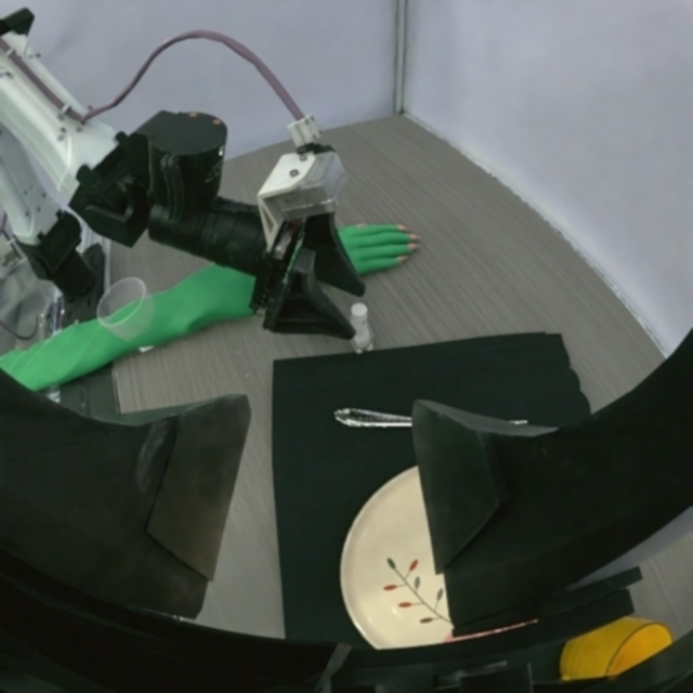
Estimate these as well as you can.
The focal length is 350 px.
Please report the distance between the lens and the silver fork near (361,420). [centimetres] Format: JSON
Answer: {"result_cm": 35.2}
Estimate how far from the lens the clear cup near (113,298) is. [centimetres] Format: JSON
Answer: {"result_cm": 37.7}
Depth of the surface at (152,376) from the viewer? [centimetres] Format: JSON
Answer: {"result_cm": 39.4}
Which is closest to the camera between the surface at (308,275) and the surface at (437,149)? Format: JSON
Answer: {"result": "surface at (308,275)"}
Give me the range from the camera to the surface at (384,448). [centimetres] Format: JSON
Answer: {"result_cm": 33.9}
